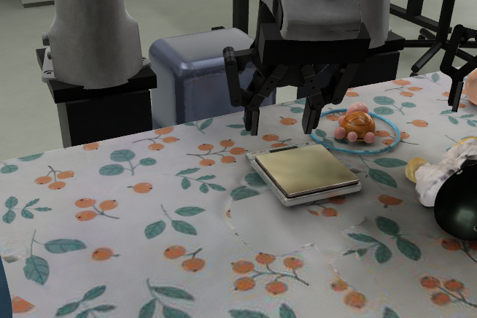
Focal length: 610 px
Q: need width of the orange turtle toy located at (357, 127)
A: 5.4 centimeters
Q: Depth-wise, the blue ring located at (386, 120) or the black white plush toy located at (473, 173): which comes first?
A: the black white plush toy
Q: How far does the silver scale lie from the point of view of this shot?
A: 74.3 centimeters
